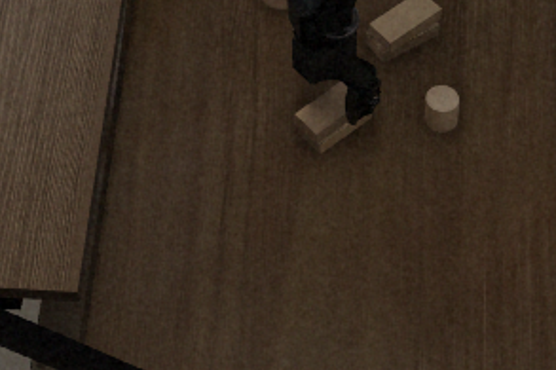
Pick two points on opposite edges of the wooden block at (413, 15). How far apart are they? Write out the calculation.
Actual size: about 6.3 cm
Endpoints: (377, 39), (434, 2)
Size in the image = sqrt((434 - 377)^2 + (39 - 2)^2) = 68 px
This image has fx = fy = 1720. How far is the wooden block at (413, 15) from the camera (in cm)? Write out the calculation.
Depth = focal length * actual size / size in the image = 1720 * 6.3 / 68 = 159.4 cm
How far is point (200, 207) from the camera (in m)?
1.495
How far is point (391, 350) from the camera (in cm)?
139.3
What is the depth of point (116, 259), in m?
1.476
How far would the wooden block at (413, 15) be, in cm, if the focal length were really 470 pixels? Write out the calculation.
Depth = focal length * actual size / size in the image = 470 * 6.3 / 68 = 43.5 cm
